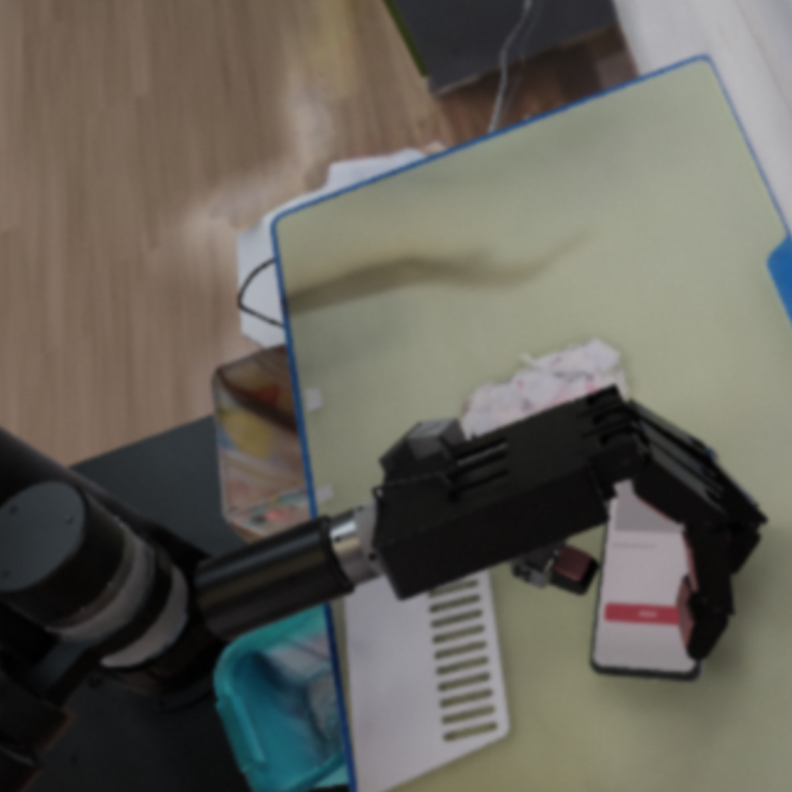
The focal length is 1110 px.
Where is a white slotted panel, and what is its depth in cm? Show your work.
Position in the image: (392, 625)
Edges: (349, 690), (504, 679)
Span in pixels = sqrt((504 - 349)**2 + (690 - 679)**2) = 155 px
Actual span ~ 12.1 cm
Distance from the camera = focal length * actual span / span in pixels = 1110 * 12.1 / 155 = 86.7 cm
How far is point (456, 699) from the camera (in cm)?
81.6
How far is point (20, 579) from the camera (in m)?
0.58
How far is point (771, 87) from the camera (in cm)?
78.0
